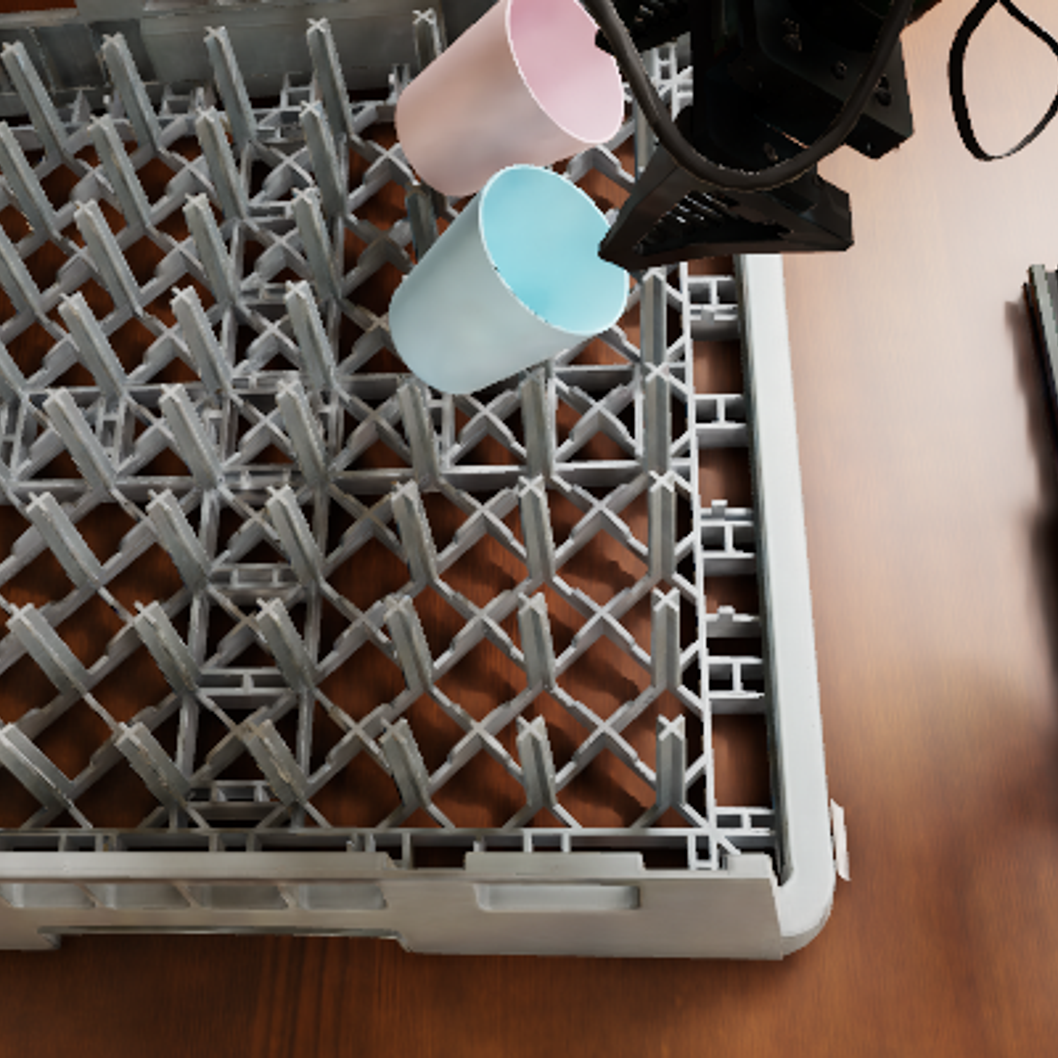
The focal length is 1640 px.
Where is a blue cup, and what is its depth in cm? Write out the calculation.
Pixel: (554, 279)
Edge pixels: (422, 380), (596, 206)
Size in the image = √((596 − 422)² + (380 − 206)²) = 246 px
Real size ≈ 10.2 cm
Distance = focal length × real size / size in the image = 1640 × 10.2 / 246 = 68.0 cm
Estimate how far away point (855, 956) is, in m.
0.661
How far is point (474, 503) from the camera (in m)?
0.751
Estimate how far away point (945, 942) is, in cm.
65.8
